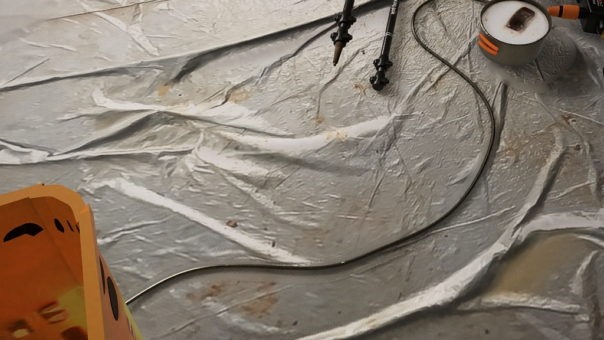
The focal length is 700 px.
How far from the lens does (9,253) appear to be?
764 mm

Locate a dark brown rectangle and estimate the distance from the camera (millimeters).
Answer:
(519, 18), 1273 millimeters

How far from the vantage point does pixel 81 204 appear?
2.292ft

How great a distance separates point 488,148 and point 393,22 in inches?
12.79

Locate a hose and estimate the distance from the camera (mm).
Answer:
[367,254], 1100 mm

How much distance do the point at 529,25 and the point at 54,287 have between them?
925 mm

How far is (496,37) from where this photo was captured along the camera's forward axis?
4.125 feet

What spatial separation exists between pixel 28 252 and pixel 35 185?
9.9cm

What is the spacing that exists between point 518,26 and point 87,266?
0.917 m

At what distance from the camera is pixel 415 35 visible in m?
1.345

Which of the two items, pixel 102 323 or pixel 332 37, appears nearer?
pixel 102 323

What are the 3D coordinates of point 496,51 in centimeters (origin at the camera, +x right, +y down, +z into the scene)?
(35.4, -21.6, 126.8)

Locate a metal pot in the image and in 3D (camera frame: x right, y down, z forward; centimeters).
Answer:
[500, 42], at (35.4, -22.6, 124.2)

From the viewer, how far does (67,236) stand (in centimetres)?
76.5

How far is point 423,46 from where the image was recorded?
1.329 m

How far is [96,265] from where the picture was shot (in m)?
0.660

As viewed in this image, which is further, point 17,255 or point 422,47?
point 422,47

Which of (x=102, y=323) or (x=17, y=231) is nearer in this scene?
(x=102, y=323)

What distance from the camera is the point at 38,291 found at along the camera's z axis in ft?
2.728

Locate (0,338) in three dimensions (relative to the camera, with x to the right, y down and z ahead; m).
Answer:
(-0.380, 0.212, 0.878)

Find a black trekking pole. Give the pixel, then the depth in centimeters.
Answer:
(339,36), 115.4 centimeters
